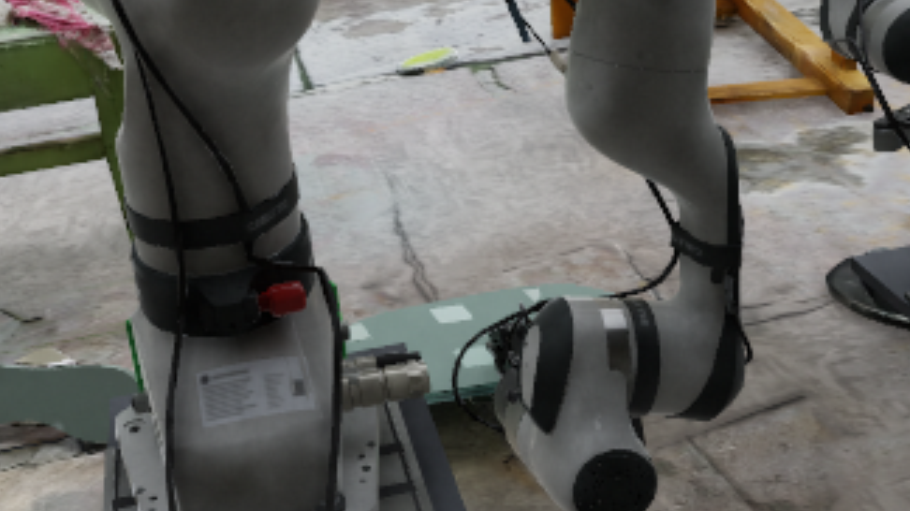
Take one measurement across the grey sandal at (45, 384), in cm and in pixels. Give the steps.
True span ≈ 9.7 cm
Edge pixels: (40, 426), (51, 348)
Apparent span = sqrt((51 - 40)^2 + (426 - 348)^2) = 79 px
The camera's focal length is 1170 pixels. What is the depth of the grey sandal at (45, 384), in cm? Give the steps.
Distance from the camera = focal length * true span / apparent span = 1170 * 9.7 / 79 = 143.7 cm
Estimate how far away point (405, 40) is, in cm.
255.8
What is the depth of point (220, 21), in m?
0.60
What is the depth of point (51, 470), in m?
1.32
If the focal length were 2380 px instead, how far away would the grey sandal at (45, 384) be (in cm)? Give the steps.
Distance from the camera = focal length * true span / apparent span = 2380 * 9.7 / 79 = 292.2 cm
